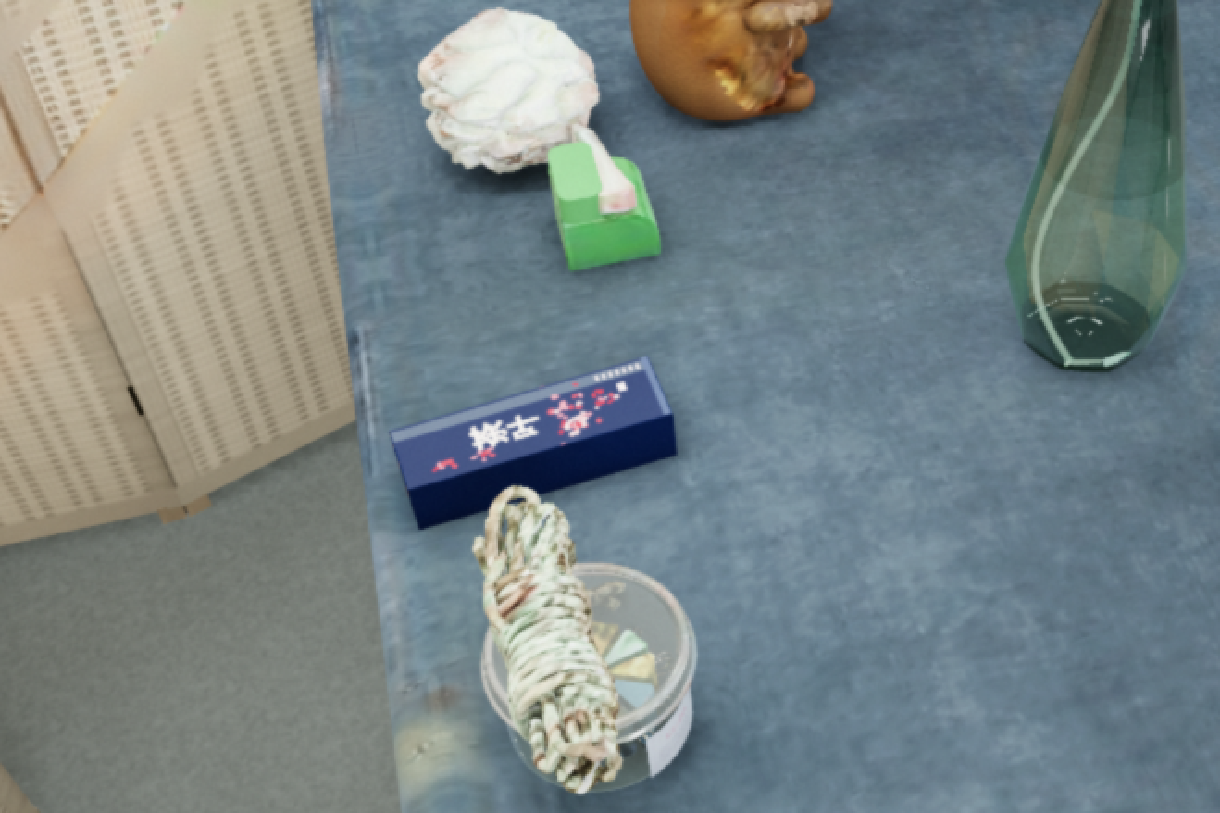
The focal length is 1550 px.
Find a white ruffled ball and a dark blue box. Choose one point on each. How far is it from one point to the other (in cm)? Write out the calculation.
White ruffled ball: at (497, 108), depth ≈ 102.7 cm
Dark blue box: at (558, 428), depth ≈ 87.2 cm
Offset across the image ≈ 21.8 cm
Depth offset = 102.7 − 87.2 = 15.5 cm
Distance = √(offset across the image² + depth offset²) = √(21.8² + 15.5²) = 26.7 cm
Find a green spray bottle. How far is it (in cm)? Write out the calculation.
Position in the image: (1104, 160)
Edges: (1033, 173), (1186, 173)
Size in the image = 1186 − 1033 = 153 px
Physical size ≈ 7.8 cm
Distance = focal length × physical size / size in the image = 1550 × 7.8 / 153 = 79.0 cm
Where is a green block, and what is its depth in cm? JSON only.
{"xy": [576, 193], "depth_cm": 98.0}
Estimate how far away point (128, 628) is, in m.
1.819
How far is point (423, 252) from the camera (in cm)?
105.0
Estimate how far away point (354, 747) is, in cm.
167.1
